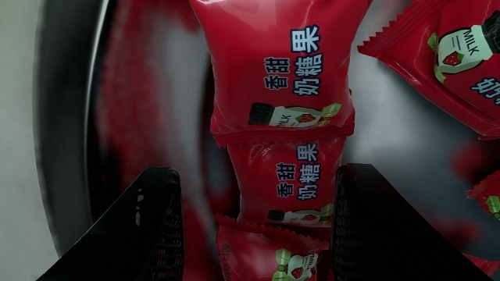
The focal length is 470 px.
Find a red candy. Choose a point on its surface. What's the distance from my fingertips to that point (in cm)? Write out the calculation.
Where the fingertips would meet: pixel (260, 207), depth ≈ 9.1 cm
Red candy: pixel (244, 258), depth ≈ 11.7 cm
Ahead = object depth - fingertip depth = 11.7 - 9.1 = 2.6 cm
Right of the fingertips ≈ -0.3 cm
Down from the fingertips ≈ 1.6 cm
Total distance = √(ahead² + right² + down²) = √(2.6² + (-0.3)² + 1.6²) = 3.1 cm
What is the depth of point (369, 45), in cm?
9.9
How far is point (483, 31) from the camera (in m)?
0.08
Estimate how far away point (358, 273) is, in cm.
7.4
